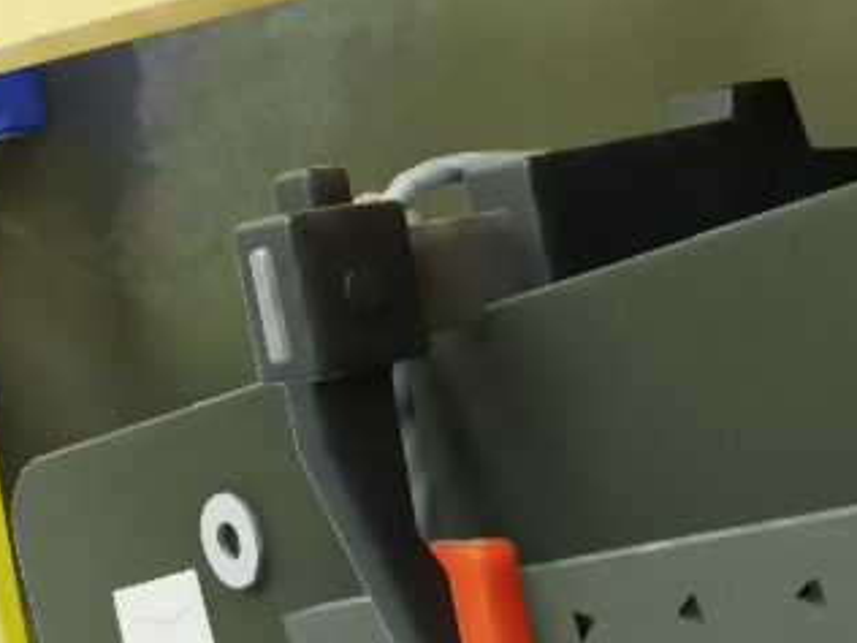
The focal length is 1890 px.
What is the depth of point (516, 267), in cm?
34.0
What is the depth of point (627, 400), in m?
0.311
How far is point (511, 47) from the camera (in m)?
1.793
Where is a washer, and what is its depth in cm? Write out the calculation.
Location: (212, 546)
Edges: (231, 493), (231, 585)
Span in pixels = 585 - 493 = 92 px
True span ≈ 2.1 cm
Depth = focal length · true span / span in pixels = 1890 · 2.1 / 92 = 43.1 cm
